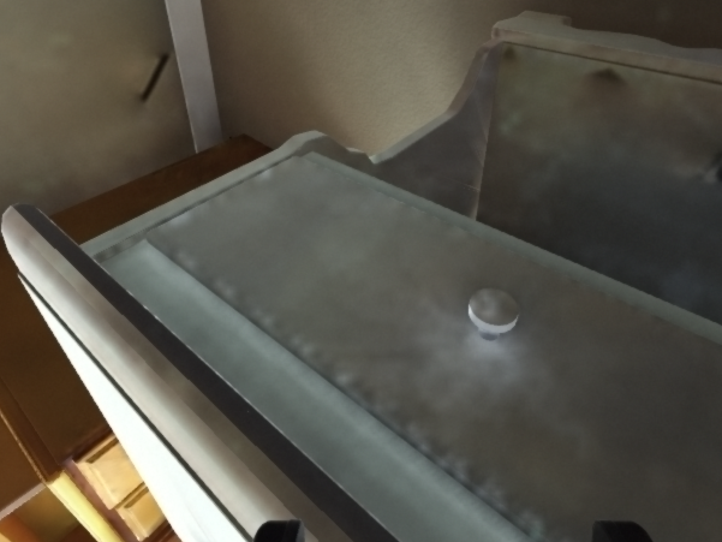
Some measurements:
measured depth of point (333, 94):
98 centimeters.
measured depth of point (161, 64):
114 centimeters.
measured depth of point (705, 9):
47 centimeters.
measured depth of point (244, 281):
25 centimeters.
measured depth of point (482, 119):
61 centimeters.
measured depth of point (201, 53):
119 centimeters.
